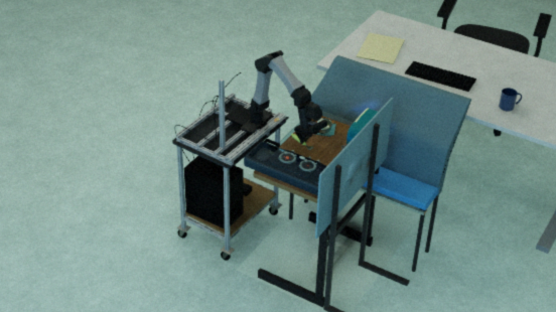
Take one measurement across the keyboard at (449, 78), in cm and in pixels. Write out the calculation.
Real size ≈ 35.8 cm
Opposite edges: (409, 67), (473, 85)
Apparent size = √((473 - 409)² + (85 - 67)²) = 66 px
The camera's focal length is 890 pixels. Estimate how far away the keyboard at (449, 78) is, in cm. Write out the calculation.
Depth = focal length × real size / apparent size = 890 × 35.8 / 66 = 482.8 cm
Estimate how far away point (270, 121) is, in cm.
445.9
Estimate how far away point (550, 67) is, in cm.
486.7
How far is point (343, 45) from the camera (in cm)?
500.5
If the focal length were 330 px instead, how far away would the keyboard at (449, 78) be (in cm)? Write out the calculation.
Depth = focal length × real size / apparent size = 330 × 35.8 / 66 = 179.0 cm
